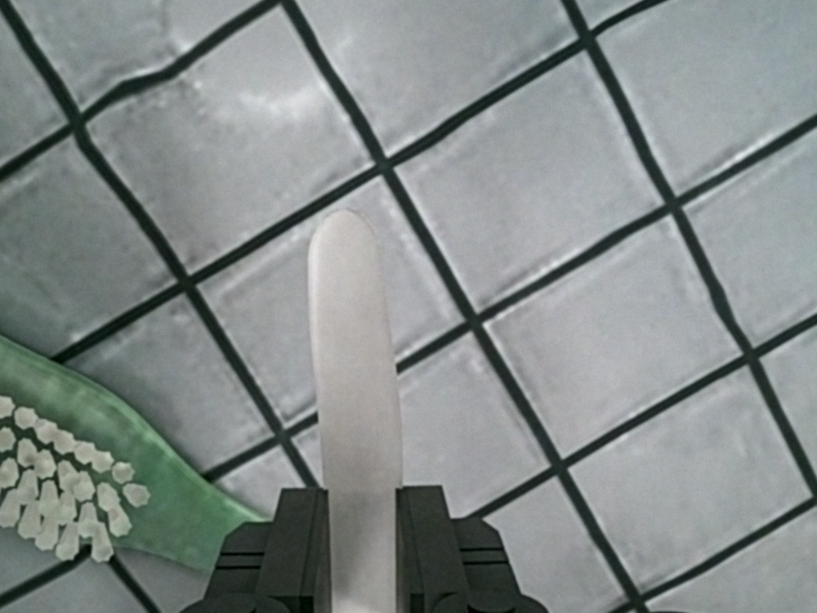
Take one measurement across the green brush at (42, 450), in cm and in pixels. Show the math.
Actual size ≈ 3.4 cm
Edge pixels: (2, 526), (82, 376)
Size in pixels = √((82 − 2)² + (526 − 376)²) = 170 px
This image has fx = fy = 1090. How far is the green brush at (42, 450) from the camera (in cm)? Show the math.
Depth = focal length × actual size ÷ size in pixels = 1090 × 3.4 ÷ 170 = 21.8 cm
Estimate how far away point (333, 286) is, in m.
0.142
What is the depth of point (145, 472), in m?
0.230
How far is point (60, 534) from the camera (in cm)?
23.3
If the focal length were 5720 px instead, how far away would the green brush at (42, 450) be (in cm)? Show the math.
Depth = focal length × actual size ÷ size in pixels = 5720 × 3.4 ÷ 170 = 114.4 cm
